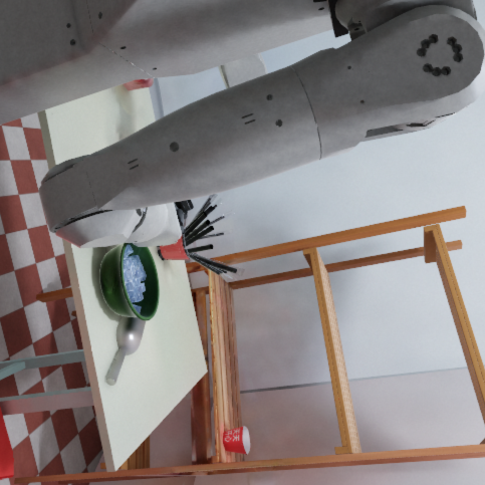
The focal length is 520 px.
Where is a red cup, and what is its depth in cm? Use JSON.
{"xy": [241, 435], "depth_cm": 153.3}
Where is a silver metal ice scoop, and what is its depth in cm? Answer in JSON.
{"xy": [128, 331], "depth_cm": 105.6}
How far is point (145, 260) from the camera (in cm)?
114.6
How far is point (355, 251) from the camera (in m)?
2.136
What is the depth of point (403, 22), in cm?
54.3
